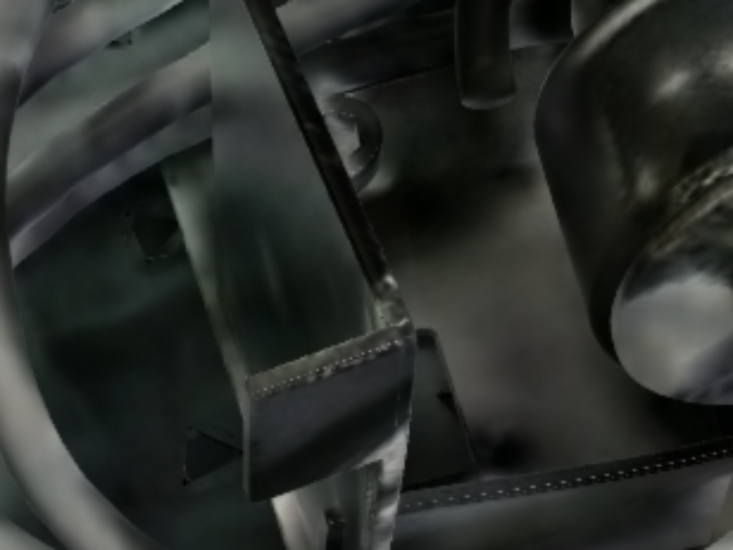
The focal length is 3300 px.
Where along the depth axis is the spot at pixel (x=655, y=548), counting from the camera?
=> I'd say 11.6 inches.
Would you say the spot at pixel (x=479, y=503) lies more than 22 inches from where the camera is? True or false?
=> False
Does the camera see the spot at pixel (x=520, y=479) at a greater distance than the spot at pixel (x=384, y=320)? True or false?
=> True
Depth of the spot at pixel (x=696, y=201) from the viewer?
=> Its depth is about 10.8 inches.
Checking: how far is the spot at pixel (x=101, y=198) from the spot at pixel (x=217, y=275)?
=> I'd say 0.8 inches.
